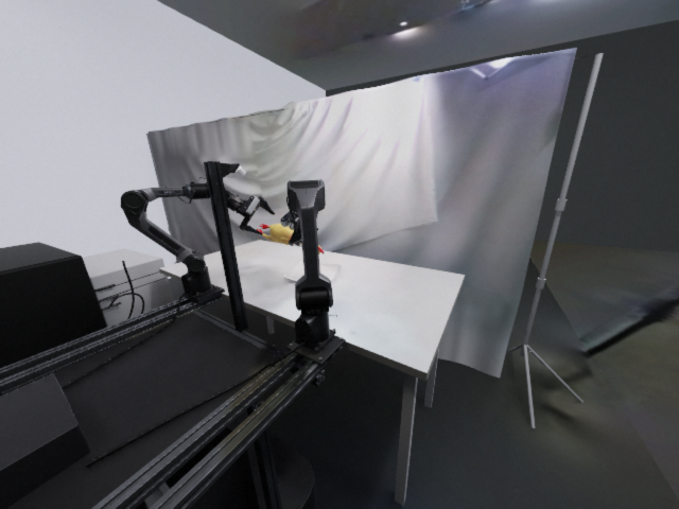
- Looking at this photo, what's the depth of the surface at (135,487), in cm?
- Around 38.1 cm
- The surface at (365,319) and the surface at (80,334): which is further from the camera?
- The surface at (80,334)
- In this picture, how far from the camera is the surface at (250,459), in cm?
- Around 93.3 cm
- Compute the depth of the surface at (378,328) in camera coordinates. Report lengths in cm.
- Around 76.8 cm
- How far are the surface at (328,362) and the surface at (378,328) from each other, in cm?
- Around 19.7 cm
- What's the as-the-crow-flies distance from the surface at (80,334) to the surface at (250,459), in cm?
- Around 93.6 cm
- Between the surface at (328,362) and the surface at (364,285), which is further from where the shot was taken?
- The surface at (364,285)
